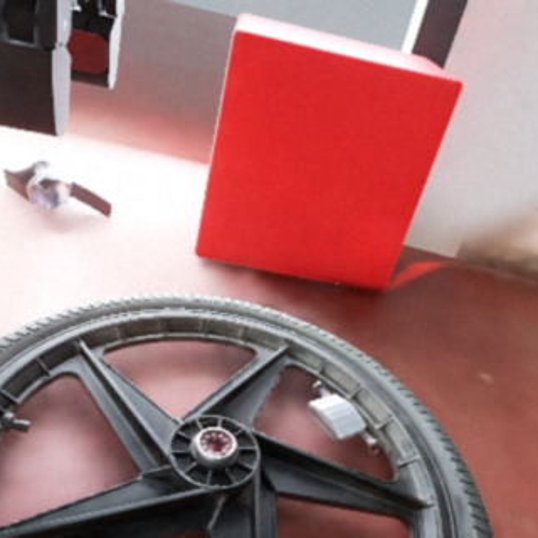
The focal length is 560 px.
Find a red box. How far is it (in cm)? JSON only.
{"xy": [342, 121], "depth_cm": 74.4}
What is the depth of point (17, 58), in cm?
30.0
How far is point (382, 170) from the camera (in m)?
0.777
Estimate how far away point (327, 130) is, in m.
0.750
